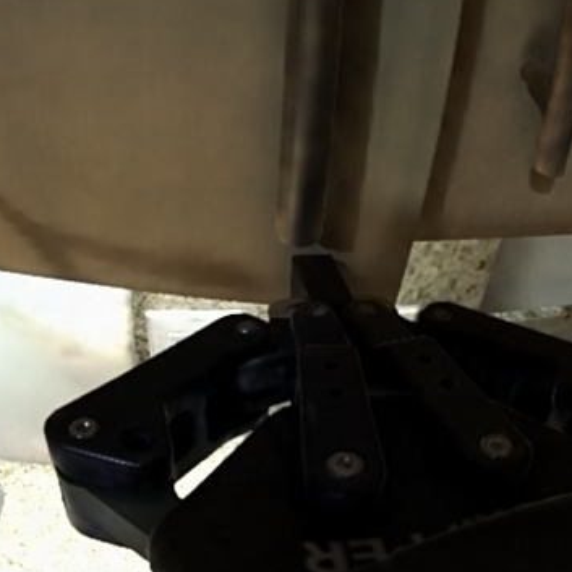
Between the point at [420, 537] and the point at [316, 36], the more distant from the lens is the point at [316, 36].
When the point at [514, 438] and the point at [104, 564] are compared by camera distance, the farther is the point at [104, 564].
The point at [59, 213] is at a depth of 6.6 in.
